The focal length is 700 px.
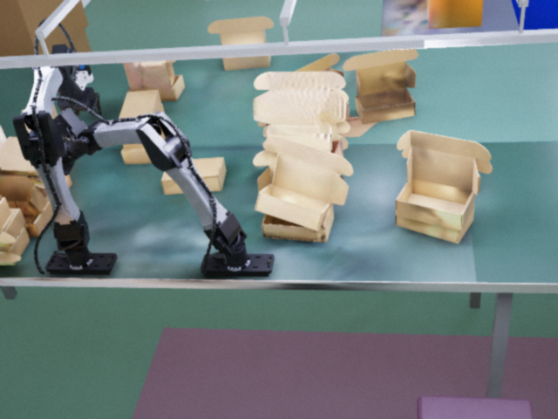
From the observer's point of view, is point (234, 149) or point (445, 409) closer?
point (445, 409)

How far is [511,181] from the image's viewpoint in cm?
211.0

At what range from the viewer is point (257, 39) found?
2.821 meters

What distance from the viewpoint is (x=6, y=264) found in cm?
207.7

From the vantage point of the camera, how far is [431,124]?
2.407 meters

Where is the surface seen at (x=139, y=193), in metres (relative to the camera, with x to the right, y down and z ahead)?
(-0.456, -0.053, 2.290)

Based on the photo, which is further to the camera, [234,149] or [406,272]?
[234,149]

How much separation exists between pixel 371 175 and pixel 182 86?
980mm

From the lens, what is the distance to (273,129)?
2104mm

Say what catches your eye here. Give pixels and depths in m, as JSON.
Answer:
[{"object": "box", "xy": [301, 111], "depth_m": 2.074}]

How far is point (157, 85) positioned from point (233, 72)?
1.113ft

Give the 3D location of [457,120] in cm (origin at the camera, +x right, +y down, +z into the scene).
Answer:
(61.0, -30.3, 240.5)

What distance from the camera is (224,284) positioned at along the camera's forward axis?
6.316 ft

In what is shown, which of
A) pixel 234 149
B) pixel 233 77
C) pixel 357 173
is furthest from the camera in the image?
pixel 233 77

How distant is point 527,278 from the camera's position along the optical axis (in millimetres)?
1788

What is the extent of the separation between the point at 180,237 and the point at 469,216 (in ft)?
2.731

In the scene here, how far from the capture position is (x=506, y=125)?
7.705 ft

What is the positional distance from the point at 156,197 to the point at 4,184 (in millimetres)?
459
